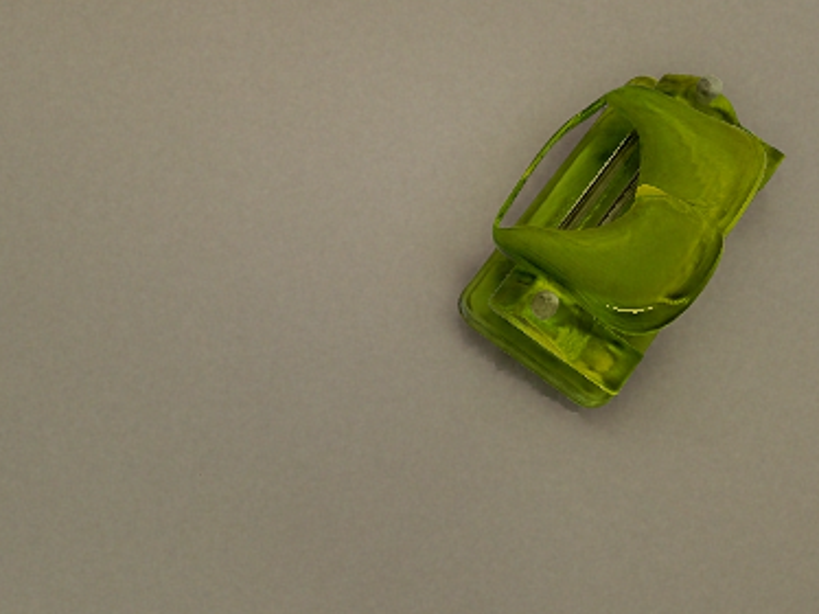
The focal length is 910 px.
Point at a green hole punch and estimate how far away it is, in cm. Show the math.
Location: (563, 321)
Endpoints: (519, 361), (720, 83)
Size in pixels = √((720 − 519)² + (361 − 83)²) = 343 px
Real size ≈ 9.8 cm
Distance from the camera = focal length × real size ÷ size in pixels = 910 × 9.8 ÷ 343 = 26.0 cm
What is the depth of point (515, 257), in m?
0.253
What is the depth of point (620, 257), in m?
0.244
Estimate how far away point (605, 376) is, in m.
0.253
